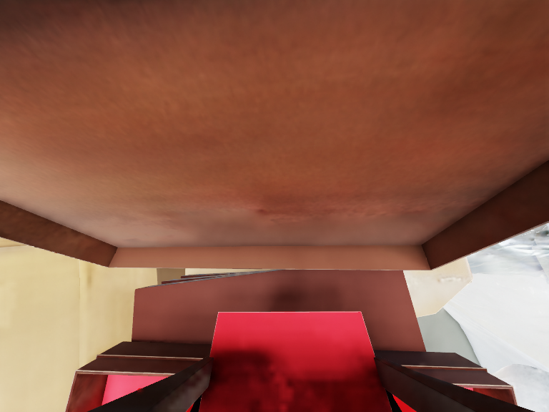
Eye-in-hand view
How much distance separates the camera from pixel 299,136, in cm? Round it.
Approximately 10cm.

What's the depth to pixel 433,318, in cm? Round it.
Approximately 53cm.

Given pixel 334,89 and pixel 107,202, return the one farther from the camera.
Pixel 107,202.

